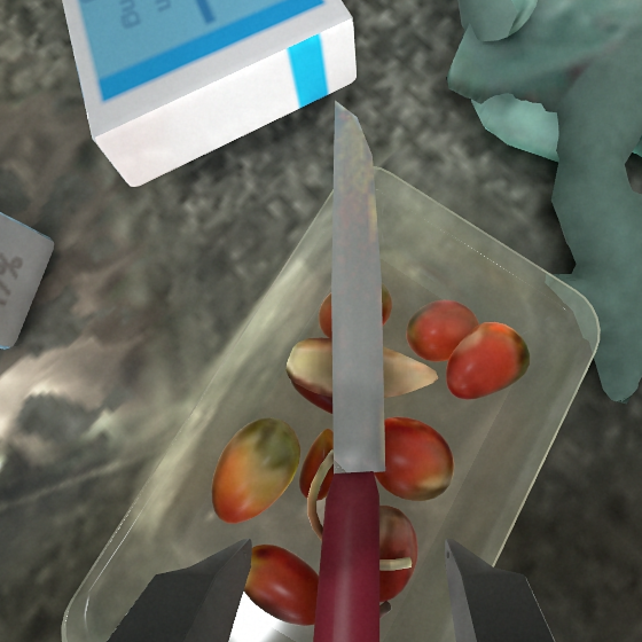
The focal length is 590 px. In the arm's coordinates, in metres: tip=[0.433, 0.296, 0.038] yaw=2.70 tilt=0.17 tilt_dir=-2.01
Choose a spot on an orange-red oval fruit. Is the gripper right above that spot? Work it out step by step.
Orange-red oval fruit: at (241, 499)
Going straight down, the gripper lands at: (351, 550)
Offset right in the image ≈ -0.032 m
Offset up in the image ≈ 0.011 m
Image right, in the arm's axes = (cos(yaw), sin(yaw)) = (cos(2.70), sin(2.70)) = (-0.904, 0.427)
Image up, in the arm's axes = (-sin(yaw), cos(yaw)) = (-0.427, -0.904)
Move = offset right · image right + offset up · image up = -0.032 · (-0.904, 0.427) + 0.011 · (-0.427, -0.904) = (0.024, -0.024) m
New position = tip + move = (0.433, 0.296) + (0.024, -0.024) = (0.457, 0.272) m
Distance to move = √(0.024² + (-0.024)²) = 0.034 m
Lined up (within 0.02 m)? 0.034 ≥ 0.02, so no
